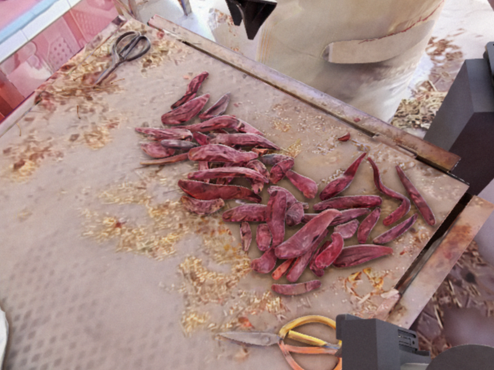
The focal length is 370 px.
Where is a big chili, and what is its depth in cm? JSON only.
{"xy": [326, 217], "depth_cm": 66.3}
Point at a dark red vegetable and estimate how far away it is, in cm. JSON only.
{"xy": [287, 165], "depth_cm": 74.3}
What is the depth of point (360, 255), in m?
0.641
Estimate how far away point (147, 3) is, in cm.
177.1
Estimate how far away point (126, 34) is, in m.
1.007
